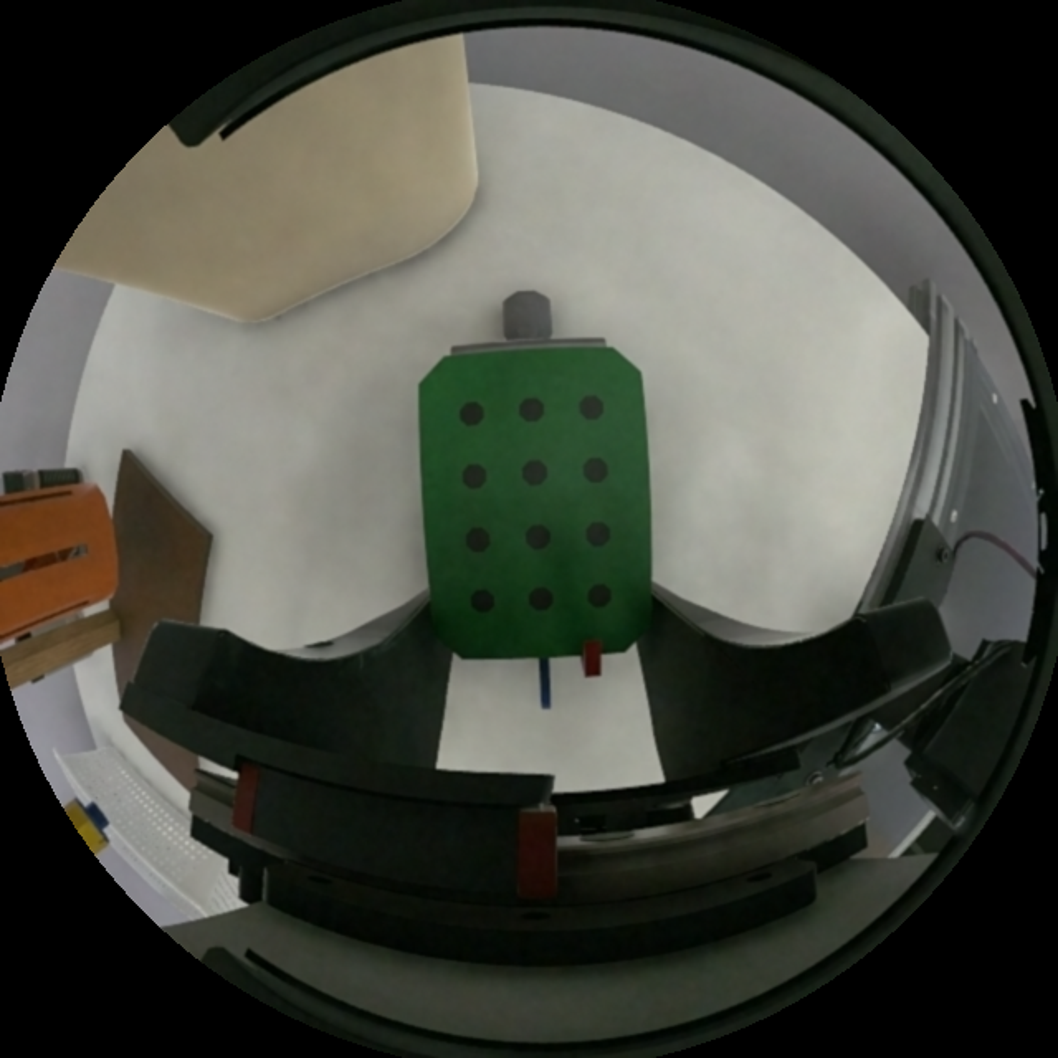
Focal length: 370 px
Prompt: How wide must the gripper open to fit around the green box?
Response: 6.6 centimetres or so.

